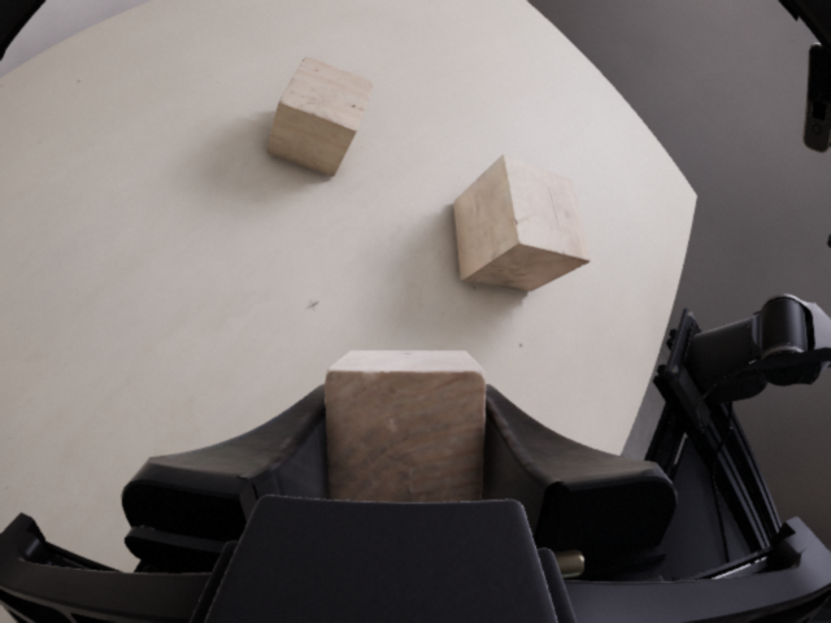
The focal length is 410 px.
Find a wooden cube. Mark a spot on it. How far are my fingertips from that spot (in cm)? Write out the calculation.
Where the fingertips would meet: at (406, 412), depth ~ 12.2 cm
Wooden cube: at (526, 252), depth ~ 29.2 cm
Ahead = object depth - fingertip depth = 29.2 - 12.2 = 17.0 cm
Right of the fingertips ~ 8.4 cm
Down from the fingertips ~ -7.4 cm
Straight-line distance = sqrt(ahead**2 + right**2 + down**2) = sqrt(17.0**2 + 8.4**2 + (-7.4)**2) = 20.4 cm
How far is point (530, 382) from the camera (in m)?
0.350
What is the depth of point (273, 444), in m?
0.075
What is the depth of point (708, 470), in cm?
47.3
